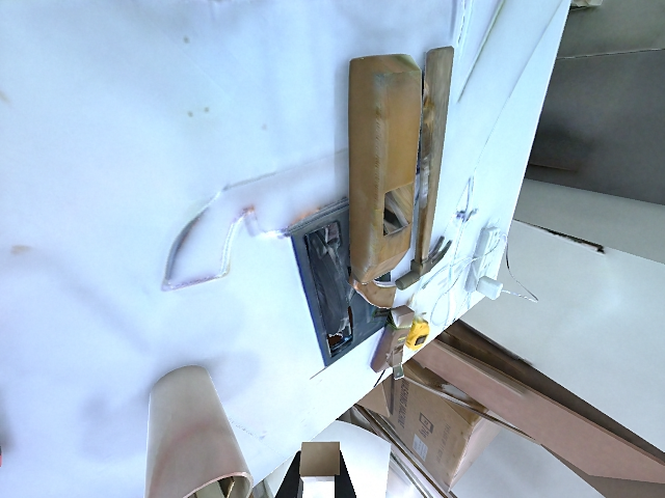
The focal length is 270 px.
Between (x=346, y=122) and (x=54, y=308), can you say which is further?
(x=346, y=122)

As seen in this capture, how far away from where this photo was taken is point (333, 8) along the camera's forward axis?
0.220 meters

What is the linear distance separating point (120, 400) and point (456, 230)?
0.512m

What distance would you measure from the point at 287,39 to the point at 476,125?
30.4 centimetres

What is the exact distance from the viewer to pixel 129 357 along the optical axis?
0.241 m

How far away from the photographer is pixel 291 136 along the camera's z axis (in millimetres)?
243

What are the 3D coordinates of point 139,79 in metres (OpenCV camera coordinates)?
(-0.123, -0.109, 0.172)

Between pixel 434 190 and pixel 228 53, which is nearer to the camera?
pixel 228 53

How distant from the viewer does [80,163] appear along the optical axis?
173mm

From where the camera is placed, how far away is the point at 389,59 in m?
0.224

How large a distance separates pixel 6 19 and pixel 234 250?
0.183m

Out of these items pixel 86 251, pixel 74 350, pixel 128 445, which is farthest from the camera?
pixel 128 445

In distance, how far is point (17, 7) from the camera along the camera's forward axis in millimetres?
136

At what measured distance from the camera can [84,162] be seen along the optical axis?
6.83 inches

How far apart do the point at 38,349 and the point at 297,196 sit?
0.234 metres

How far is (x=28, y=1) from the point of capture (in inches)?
5.42

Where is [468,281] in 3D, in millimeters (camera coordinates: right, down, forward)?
(296, 71, 588)
